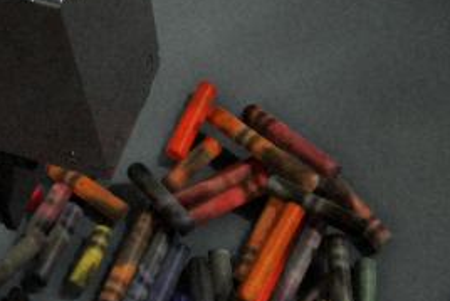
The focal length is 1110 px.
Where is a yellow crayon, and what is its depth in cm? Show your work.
Location: (91, 259)
Endpoints: (75, 289), (106, 227)
Span in pixels = sqrt((106 - 75)**2 + (289 - 227)**2) = 69 px
Real span ~ 2.8 cm
Depth = focal length * real span / span in pixels = 1110 * 2.8 / 69 = 45.0 cm
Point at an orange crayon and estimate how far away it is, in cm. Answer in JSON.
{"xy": [256, 274], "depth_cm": 41.5}
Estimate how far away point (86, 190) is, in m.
0.441
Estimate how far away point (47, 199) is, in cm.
44.0
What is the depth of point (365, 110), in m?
0.460
